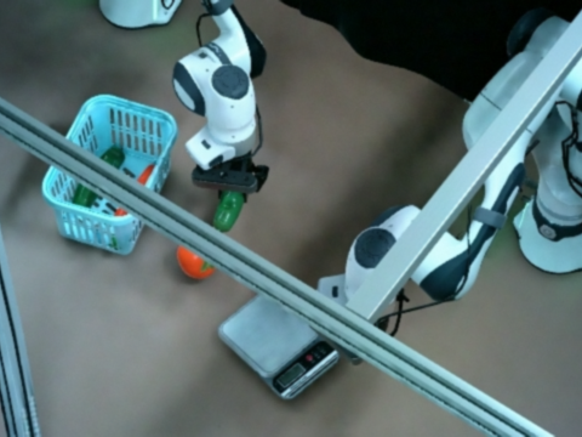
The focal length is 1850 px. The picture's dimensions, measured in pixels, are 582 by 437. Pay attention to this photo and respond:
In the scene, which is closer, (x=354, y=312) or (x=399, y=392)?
(x=354, y=312)

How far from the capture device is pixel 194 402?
344.0cm

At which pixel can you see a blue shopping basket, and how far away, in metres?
[158,177], 3.630 metres

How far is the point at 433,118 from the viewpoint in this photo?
381.0 centimetres

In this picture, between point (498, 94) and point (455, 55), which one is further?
point (455, 55)

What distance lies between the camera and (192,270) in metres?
3.534

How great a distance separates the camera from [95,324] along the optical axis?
353.0 centimetres

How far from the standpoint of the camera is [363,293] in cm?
215.9

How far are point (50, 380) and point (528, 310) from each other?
0.919 m

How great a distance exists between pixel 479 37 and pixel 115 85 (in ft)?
2.503

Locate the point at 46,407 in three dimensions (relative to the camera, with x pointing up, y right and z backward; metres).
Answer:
(-0.350, -0.453, -3.431)

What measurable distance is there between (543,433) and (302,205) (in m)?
1.668

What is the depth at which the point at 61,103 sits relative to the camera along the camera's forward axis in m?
3.821

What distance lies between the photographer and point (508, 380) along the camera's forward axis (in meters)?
3.473

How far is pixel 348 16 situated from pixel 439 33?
0.223m

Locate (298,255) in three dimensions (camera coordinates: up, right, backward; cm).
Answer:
(-7.2, 1.5, -362.1)

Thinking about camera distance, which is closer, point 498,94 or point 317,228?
point 498,94

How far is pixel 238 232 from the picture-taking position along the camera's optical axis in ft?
11.975
